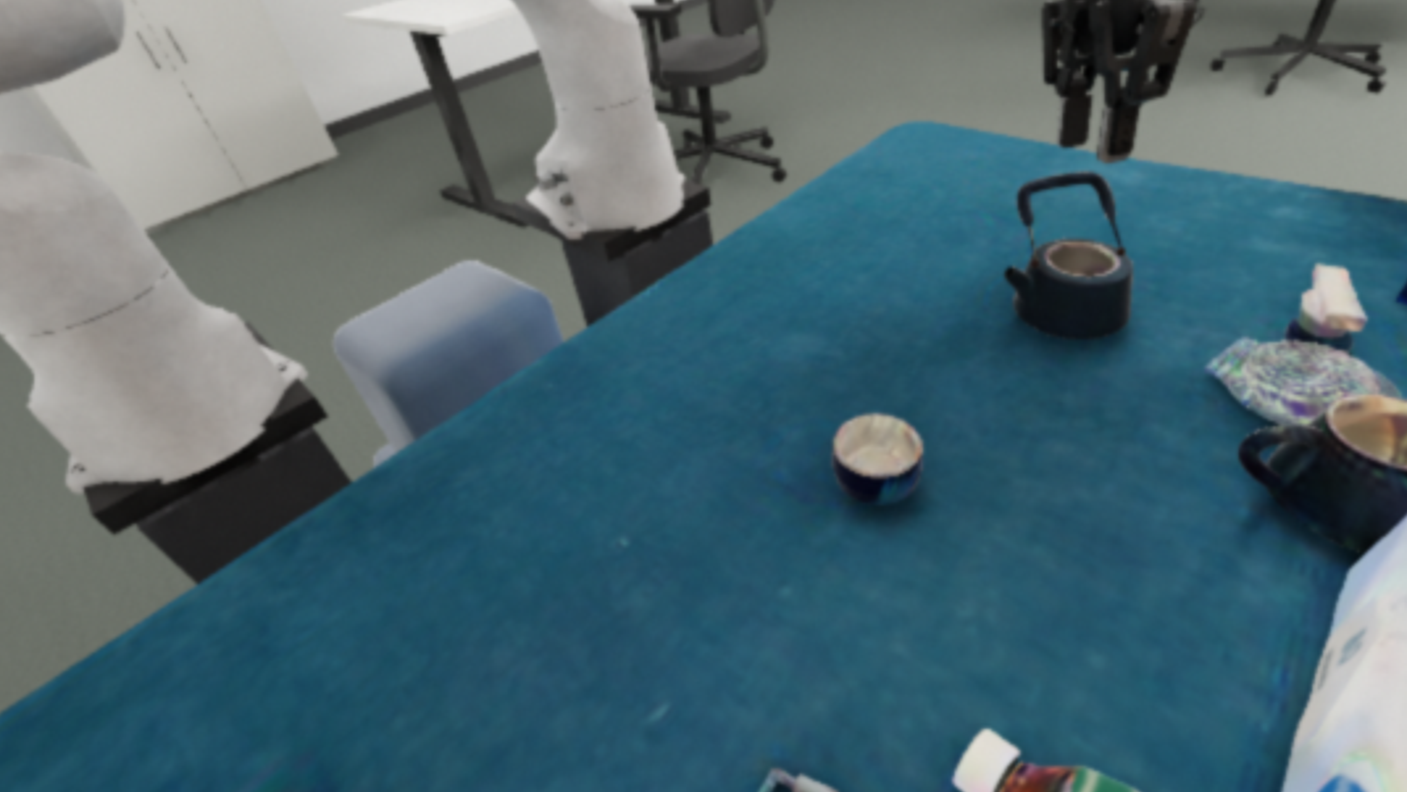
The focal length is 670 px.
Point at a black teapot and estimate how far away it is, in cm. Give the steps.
Location: (1084, 272)
Opposite edges: (1069, 174), (1069, 338)
Size in pixels = 338 - 174 = 164 px
Real size: about 14.7 cm
Distance from the camera = focal length * real size / size in pixels = 670 * 14.7 / 164 = 60.1 cm
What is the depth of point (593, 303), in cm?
91.9
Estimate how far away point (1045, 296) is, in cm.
58.3
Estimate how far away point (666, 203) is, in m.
0.81
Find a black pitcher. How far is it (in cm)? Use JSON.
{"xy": [1395, 453], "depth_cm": 43.8}
